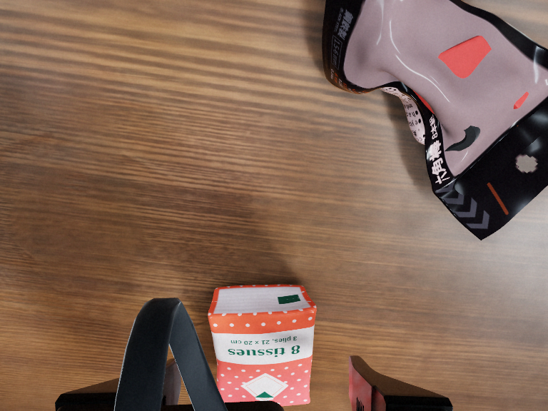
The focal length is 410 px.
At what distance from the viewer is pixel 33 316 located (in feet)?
0.802

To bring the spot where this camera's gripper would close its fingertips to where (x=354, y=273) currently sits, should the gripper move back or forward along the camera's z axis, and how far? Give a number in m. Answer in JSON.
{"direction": "forward", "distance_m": 0.028}

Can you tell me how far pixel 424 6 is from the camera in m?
0.146

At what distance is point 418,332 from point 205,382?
0.649 ft

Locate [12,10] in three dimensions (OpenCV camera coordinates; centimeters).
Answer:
(-10.9, -8.1, 17.0)

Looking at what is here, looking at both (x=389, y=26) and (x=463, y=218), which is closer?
(x=389, y=26)

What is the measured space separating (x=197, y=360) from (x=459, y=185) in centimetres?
15.1

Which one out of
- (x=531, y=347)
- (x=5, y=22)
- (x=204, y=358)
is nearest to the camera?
(x=204, y=358)

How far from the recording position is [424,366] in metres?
0.266

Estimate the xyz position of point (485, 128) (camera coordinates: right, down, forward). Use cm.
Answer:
(8.8, -3.2, 17.1)

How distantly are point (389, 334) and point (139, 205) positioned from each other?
0.549 feet

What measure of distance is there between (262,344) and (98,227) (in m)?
0.106

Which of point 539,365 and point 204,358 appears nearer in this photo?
point 204,358

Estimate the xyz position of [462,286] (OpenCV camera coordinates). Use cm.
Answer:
(10.9, 4.7, 23.7)

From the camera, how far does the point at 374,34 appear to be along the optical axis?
144mm

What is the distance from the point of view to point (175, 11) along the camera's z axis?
171 mm

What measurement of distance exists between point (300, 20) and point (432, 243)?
13.4 cm

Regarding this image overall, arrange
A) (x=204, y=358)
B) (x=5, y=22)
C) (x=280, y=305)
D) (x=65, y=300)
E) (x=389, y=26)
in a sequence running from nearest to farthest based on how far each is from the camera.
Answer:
(x=204, y=358), (x=389, y=26), (x=5, y=22), (x=280, y=305), (x=65, y=300)

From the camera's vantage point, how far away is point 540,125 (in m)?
0.181

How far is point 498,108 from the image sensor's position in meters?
0.165

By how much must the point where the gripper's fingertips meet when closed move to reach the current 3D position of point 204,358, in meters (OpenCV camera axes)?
(-0.010, -0.051, -0.114)

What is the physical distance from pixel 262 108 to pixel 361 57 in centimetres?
5.4

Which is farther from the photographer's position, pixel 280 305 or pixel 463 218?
pixel 280 305

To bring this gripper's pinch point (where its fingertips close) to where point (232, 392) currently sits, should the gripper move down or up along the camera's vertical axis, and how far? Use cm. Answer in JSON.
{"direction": "down", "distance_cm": 2.2}

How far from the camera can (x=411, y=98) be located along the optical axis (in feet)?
0.543

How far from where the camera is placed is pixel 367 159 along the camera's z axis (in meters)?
0.201

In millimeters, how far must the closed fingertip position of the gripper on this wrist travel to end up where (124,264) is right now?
97
